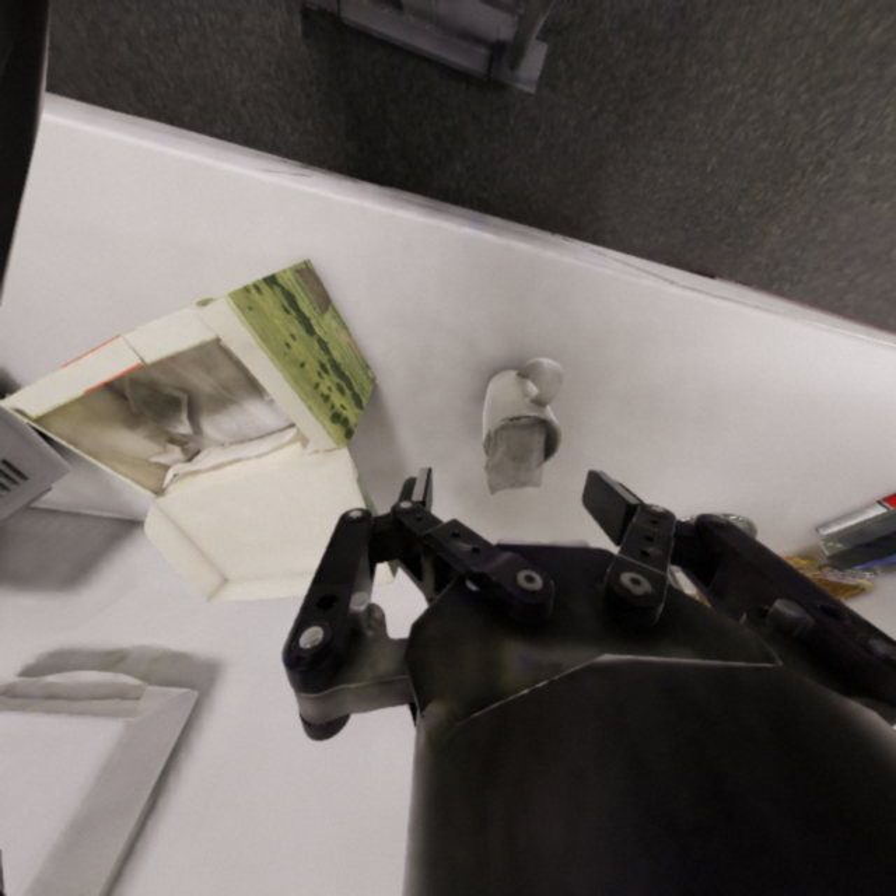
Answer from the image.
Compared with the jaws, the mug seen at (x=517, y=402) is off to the right.
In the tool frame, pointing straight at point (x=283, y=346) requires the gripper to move up.
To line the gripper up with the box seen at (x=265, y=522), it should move 0.229 metres left and 0.104 metres down.
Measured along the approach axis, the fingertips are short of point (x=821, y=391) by 0.180 metres.
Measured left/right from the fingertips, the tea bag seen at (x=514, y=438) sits 0.024 metres right.
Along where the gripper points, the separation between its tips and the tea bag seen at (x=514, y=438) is 0.081 metres.
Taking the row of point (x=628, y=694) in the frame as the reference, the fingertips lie above it.
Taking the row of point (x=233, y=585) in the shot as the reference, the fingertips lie above it.
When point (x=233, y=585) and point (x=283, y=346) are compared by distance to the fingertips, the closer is point (x=283, y=346).
